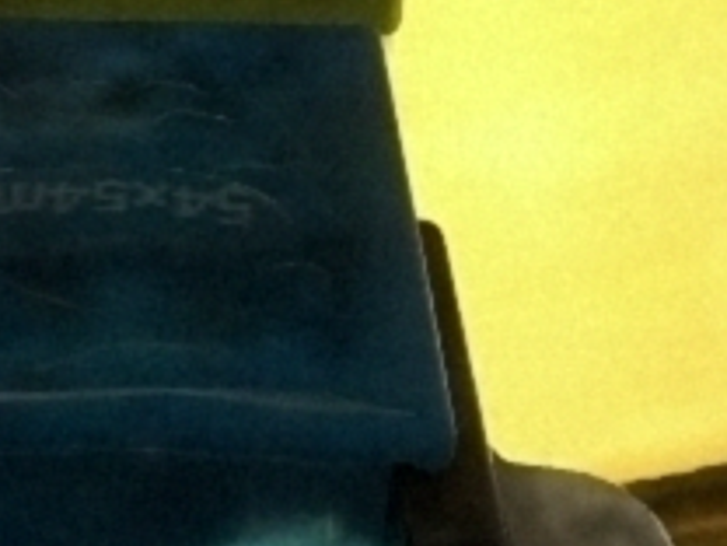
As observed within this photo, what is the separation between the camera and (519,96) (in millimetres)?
243

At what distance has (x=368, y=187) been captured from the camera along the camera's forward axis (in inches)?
5.03

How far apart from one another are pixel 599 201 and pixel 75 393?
0.538 ft

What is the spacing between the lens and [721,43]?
0.240 m

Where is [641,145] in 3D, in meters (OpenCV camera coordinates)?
(0.045, -0.021, 0.252)

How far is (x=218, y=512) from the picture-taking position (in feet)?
0.379

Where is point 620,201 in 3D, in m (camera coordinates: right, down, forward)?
(0.043, -0.012, 0.259)

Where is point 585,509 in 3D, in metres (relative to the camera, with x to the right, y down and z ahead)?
(0.016, 0.017, 0.111)

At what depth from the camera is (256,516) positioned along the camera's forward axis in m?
0.117

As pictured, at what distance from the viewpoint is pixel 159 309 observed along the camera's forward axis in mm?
118

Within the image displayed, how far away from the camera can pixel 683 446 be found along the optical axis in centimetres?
29.9

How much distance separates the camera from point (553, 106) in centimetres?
24.5

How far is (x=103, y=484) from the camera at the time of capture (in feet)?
0.374
